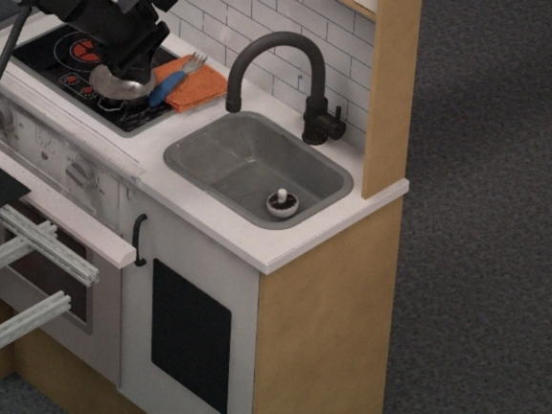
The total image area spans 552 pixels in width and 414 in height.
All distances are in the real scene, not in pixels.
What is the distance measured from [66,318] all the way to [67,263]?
1.562 feet

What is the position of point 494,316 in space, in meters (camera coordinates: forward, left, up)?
(4.352, -0.373, -0.187)

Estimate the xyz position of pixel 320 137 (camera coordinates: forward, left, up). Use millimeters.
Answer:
(3637, -63, 99)

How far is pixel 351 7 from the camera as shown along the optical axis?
3.515 meters

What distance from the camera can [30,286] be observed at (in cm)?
391.4

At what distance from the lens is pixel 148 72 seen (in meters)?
3.563

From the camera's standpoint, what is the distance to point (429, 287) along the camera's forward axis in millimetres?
4406

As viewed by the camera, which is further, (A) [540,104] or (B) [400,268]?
(A) [540,104]

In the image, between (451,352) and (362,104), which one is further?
(451,352)

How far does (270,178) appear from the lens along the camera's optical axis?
12.073ft

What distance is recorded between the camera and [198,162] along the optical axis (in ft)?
11.978

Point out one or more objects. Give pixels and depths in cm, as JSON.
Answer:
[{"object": "blue-handled fork", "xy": [167, 83], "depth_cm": 370.2}, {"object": "tap lever", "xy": [338, 126], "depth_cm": 359.8}, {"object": "orange cloth", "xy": [193, 86], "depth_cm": 371.8}, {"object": "oven knob", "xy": [85, 172], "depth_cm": 364.7}]

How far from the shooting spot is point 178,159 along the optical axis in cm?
362.3

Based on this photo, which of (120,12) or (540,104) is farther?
(540,104)

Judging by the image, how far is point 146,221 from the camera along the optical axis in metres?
3.612

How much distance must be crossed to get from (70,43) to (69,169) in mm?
239

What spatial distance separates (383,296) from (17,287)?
605 millimetres

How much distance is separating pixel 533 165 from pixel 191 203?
1312 millimetres
